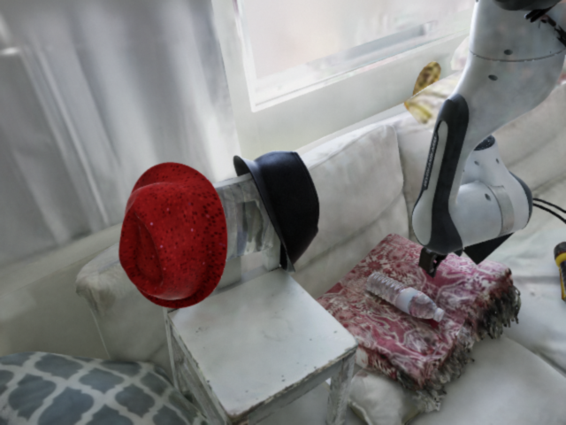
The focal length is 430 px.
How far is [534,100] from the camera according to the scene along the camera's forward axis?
539 millimetres

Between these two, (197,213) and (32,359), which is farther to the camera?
(32,359)

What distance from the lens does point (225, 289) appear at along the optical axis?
2.972 feet

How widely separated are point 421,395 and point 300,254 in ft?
1.25

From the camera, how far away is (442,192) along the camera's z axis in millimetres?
624

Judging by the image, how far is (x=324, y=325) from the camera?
82.0 centimetres

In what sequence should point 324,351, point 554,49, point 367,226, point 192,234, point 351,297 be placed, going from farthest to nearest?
point 367,226 → point 351,297 → point 324,351 → point 192,234 → point 554,49

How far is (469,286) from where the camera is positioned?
3.321 ft

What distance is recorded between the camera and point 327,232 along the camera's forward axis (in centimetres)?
117.6

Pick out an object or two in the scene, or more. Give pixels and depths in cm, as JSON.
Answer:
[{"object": "red hat", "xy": [173, 196], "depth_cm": 70.1}, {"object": "black hat", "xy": [291, 217], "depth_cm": 82.1}, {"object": "clear plastic bottle", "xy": [419, 305], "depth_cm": 99.7}]

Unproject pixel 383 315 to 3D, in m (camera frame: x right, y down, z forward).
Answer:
(0.242, 0.248, 1.045)

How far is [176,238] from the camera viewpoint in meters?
0.70

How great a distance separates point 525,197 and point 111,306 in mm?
791

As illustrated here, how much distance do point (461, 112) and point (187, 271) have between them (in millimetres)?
483

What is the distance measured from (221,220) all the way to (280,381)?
0.28m

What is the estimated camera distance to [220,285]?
35.56 inches

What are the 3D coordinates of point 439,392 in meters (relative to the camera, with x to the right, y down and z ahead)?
(0.331, 0.381, 0.920)

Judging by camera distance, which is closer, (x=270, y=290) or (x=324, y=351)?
(x=324, y=351)
